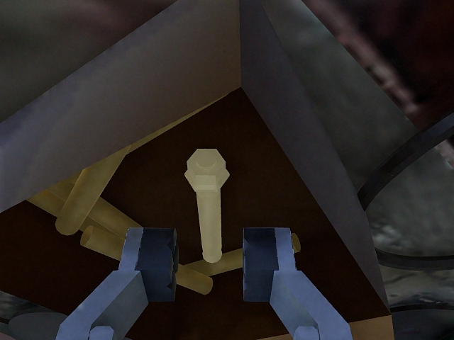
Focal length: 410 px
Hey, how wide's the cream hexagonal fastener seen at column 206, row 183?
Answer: 1.2 centimetres
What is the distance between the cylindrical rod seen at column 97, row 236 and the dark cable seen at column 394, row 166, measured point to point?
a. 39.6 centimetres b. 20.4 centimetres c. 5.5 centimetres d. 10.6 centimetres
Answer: d.
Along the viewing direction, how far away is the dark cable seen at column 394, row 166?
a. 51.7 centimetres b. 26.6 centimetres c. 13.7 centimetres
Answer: c.
